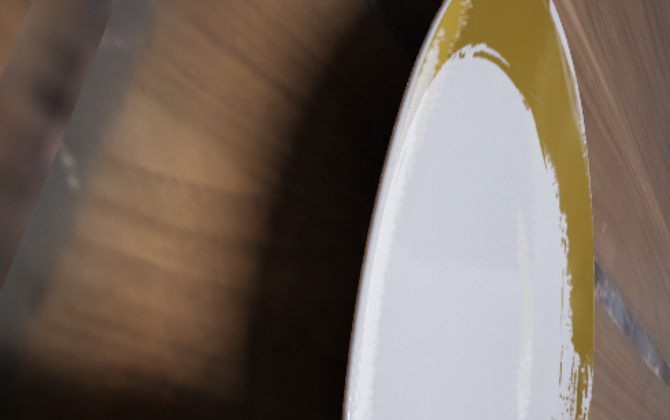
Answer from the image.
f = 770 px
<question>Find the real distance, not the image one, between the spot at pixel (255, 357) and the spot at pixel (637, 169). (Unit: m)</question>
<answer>0.385 m</answer>
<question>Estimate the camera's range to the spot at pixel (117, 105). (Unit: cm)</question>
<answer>14.0 cm</answer>
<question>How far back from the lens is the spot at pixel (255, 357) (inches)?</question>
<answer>6.9 in</answer>
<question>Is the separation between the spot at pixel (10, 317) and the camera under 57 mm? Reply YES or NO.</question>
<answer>NO</answer>
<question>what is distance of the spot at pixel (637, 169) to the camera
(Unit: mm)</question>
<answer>492 mm</answer>
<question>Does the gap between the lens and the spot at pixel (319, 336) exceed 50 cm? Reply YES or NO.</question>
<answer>NO</answer>
